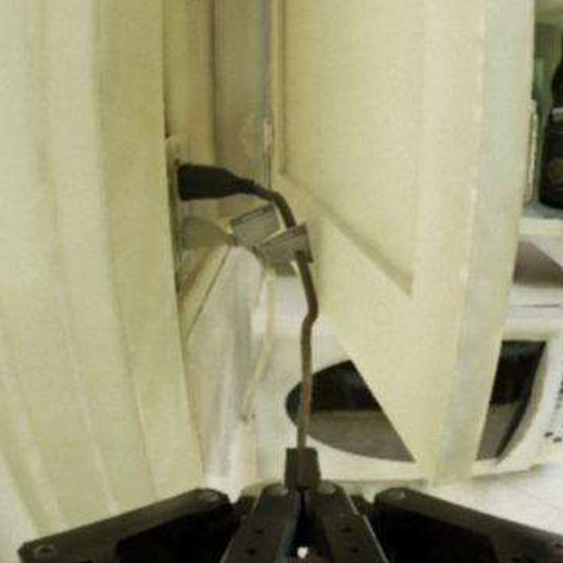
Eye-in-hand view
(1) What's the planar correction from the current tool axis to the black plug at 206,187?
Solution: 2.6 inches to the left / 5.2 inches up
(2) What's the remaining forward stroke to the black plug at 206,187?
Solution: 7.3 inches
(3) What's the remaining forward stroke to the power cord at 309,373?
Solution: 8.4 inches
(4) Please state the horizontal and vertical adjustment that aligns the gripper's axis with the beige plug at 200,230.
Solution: 2.9 inches to the left / 4.0 inches up
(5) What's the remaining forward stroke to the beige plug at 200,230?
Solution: 7.8 inches
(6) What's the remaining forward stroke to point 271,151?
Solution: 13.6 inches
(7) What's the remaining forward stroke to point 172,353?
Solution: 4.8 inches
